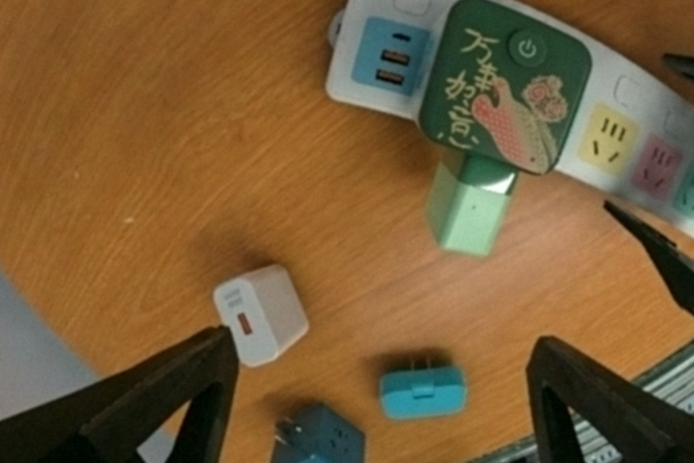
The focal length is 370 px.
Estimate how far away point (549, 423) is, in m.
0.09
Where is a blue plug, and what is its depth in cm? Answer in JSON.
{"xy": [310, 441], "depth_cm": 27.9}
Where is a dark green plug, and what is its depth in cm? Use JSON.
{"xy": [480, 53], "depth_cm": 10.6}
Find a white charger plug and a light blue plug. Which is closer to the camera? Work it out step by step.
White charger plug: at (270, 323), depth ≈ 20.2 cm
Light blue plug: at (412, 389), depth ≈ 26.2 cm
Depths: 20.2 < 26.2
Answer: white charger plug
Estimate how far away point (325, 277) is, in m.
0.25
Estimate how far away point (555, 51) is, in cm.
10.3
